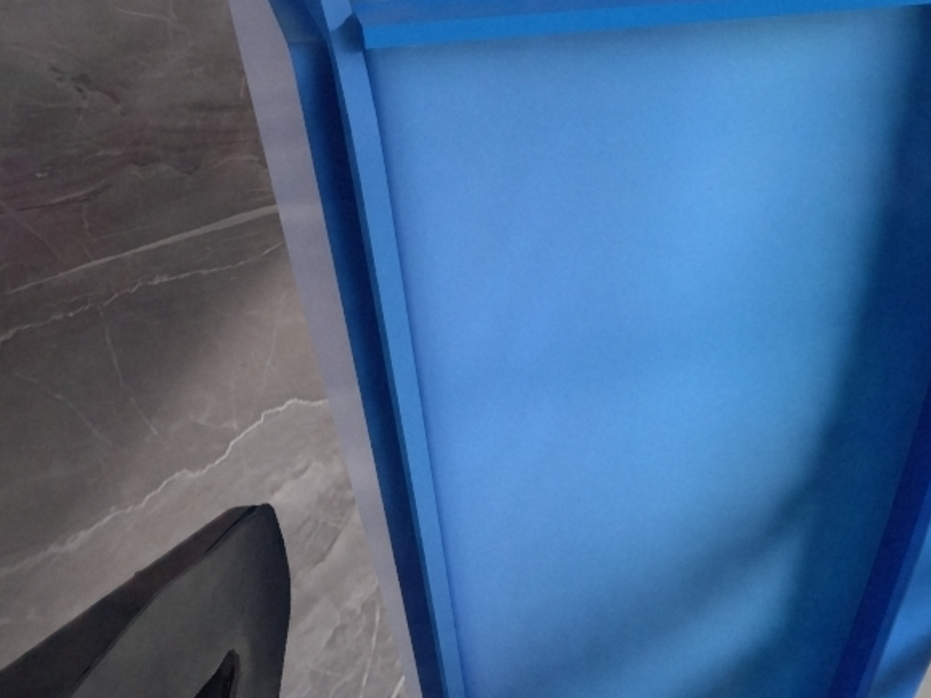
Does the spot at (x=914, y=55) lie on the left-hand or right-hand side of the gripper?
right
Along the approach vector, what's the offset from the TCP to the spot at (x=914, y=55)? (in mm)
roughly 7mm
